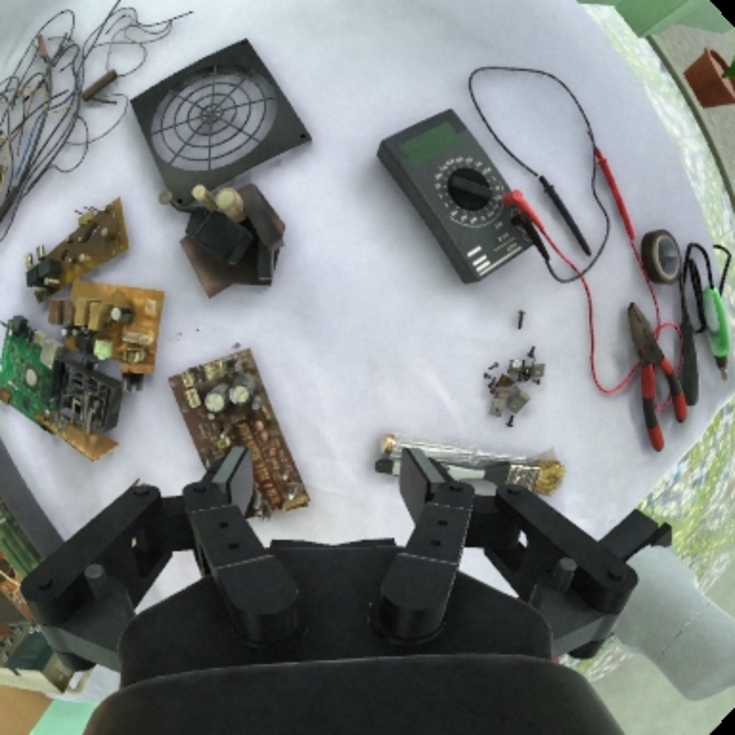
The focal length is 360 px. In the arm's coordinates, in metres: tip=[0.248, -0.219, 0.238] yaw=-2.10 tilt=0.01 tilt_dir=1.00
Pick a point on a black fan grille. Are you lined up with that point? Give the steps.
Black fan grille: at (146, 102)
Spot straight below the gripper: (324, 395)
Gap right in the picture ~ -0.169 m
Gap up in the picture ~ 0.267 m
Picture right, in the arm's axes = (cos(yaw), sin(yaw)) = (cos(-2.10), sin(-2.10)) = (-0.505, -0.863)
Picture up, in the arm's axes = (-sin(yaw), cos(yaw)) = (0.863, -0.505)
Move = gap right * picture right + gap up * picture up = -0.169 * (-0.505, -0.863) + 0.267 * (0.863, -0.505) = (0.316, 0.011) m
Target = tip + move = (0.248, -0.219) + (0.316, 0.011) = (0.564, -0.208) m
Distance to move = sqrt(0.316**2 + 0.011**2) = 0.316 m
Lined up (within 0.02 m)? 0.316 >= 0.02, so no
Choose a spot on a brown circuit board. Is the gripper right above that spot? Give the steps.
Brown circuit board: at (211, 423)
Spot straight below the gripper: (324, 395)
Gap right in the picture ~ -0.095 m
Gap up in the picture ~ -0.026 m
Picture right, in the arm's axes = (cos(yaw), sin(yaw)) = (cos(-2.10), sin(-2.10)) = (-0.505, -0.863)
Picture up, in the arm's axes = (-sin(yaw), cos(yaw)) = (0.863, -0.505)
Move = gap right * picture right + gap up * picture up = -0.095 * (-0.505, -0.863) + (-0.026) * (0.863, -0.505) = (0.026, 0.095) m
Target = tip + move = (0.248, -0.219) + (0.026, 0.095) = (0.274, -0.124) m
Distance to move = sqrt(0.026**2 + 0.095**2) = 0.098 m
Lined up (within 0.02 m)? 0.098 >= 0.02, so no
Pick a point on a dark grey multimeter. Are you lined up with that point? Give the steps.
Dark grey multimeter: at (481, 245)
Spot straight below the gripper: (324, 395)
Gap right in the picture ~ 0.117 m
Gap up in the picture ~ 0.121 m
Picture right, in the arm's axes = (cos(yaw), sin(yaw)) = (cos(-2.10), sin(-2.10)) = (-0.505, -0.863)
Picture up, in the arm's axes = (-sin(yaw), cos(yaw)) = (0.863, -0.505)
Move = gap right * picture right + gap up * picture up = 0.117 * (-0.505, -0.863) + 0.121 * (0.863, -0.505) = (0.045, -0.162) m
Target = tip + move = (0.248, -0.219) + (0.045, -0.162) = (0.293, -0.381) m
Distance to move = sqrt(0.045**2 + (-0.162)**2) = 0.168 m
Lined up (within 0.02 m)? 0.168 >= 0.02, so no
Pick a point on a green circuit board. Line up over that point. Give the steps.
Green circuit board: at (18, 366)
Spot straight below the gripper: (324, 395)
Gap right in the picture ~ -0.320 m
Gap up in the picture ~ 0.020 m
Picture right, in the arm's axes = (cos(yaw), sin(yaw)) = (cos(-2.10), sin(-2.10)) = (-0.505, -0.863)
Picture up, in the arm's axes = (-sin(yaw), cos(yaw)) = (0.863, -0.505)
Move = gap right * picture right + gap up * picture up = -0.320 * (-0.505, -0.863) + 0.020 * (0.863, -0.505) = (0.179, 0.266) m
Target = tip + move = (0.248, -0.219) + (0.179, 0.266) = (0.427, 0.047) m
Distance to move = sqrt(0.179**2 + 0.266**2) = 0.321 m
Lined up before the move (within 0.02 m)? 0.321 >= 0.02, so no
